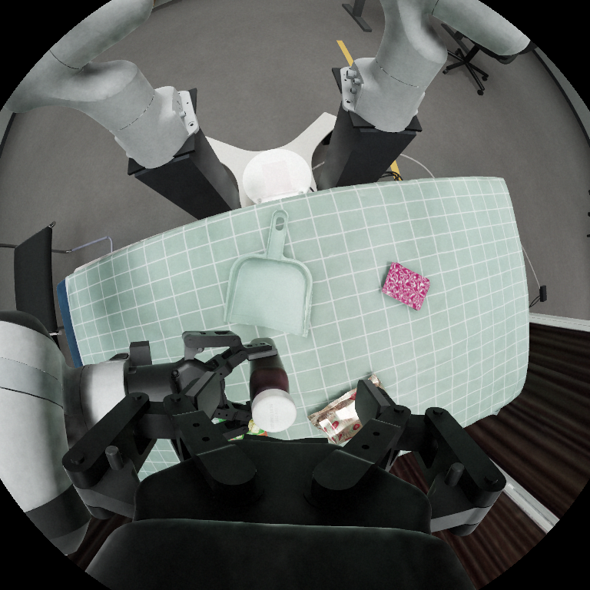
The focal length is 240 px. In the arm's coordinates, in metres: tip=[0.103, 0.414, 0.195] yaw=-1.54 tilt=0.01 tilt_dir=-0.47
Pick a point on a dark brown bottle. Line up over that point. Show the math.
Dark brown bottle: at (273, 369)
Where the gripper would land: (290, 321)
Error right in the picture ≈ -0.015 m
Error up in the picture ≈ -0.021 m
Picture right, in the arm's axes = (cos(yaw), sin(yaw)) = (cos(-1.54), sin(-1.54)) = (0.031, -1.000)
Picture up, in the arm's axes = (-sin(yaw), cos(yaw)) = (1.000, 0.031)
Move = error right · picture right + error up · picture up = -0.015 · (0.031, -1.000) + (-0.021) · (1.000, 0.031) = (-0.021, 0.014) m
New position = tip + move = (0.103, 0.414) + (-0.021, 0.014) = (0.082, 0.428) m
Distance to move = √((-0.021)² + 0.014²) = 0.025 m
Already lined up (within 0.02 m)? 0.025 ≥ 0.02, so no
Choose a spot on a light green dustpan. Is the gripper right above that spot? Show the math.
Light green dustpan: at (260, 303)
Where the gripper would land: (290, 321)
Error right in the picture ≈ -0.053 m
Error up in the picture ≈ 0.029 m
Picture right, in the arm's axes = (cos(yaw), sin(yaw)) = (cos(-1.54), sin(-1.54)) = (0.031, -1.000)
Picture up, in the arm's axes = (-sin(yaw), cos(yaw)) = (1.000, 0.031)
Move = error right · picture right + error up · picture up = -0.053 · (0.031, -1.000) + 0.029 · (1.000, 0.031) = (0.027, 0.054) m
New position = tip + move = (0.103, 0.414) + (0.027, 0.054) = (0.130, 0.468) m
Distance to move = √(0.027² + 0.054²) = 0.060 m
Lined up (within 0.02 m)? 0.060 ≥ 0.02, so no
